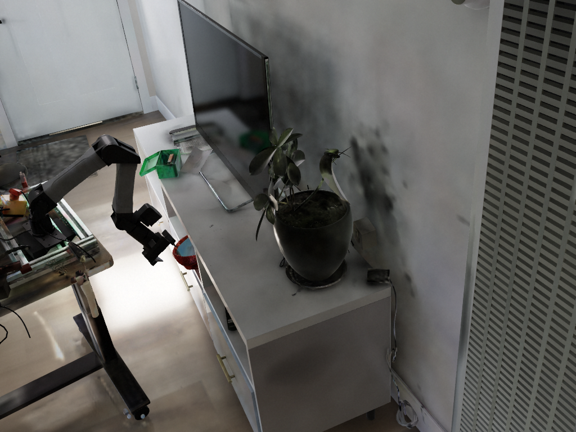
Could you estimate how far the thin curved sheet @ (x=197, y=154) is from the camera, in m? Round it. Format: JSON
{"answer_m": 2.5}
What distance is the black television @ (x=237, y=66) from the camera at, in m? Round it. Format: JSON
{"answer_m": 1.9}
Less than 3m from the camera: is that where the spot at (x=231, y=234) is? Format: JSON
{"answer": true}
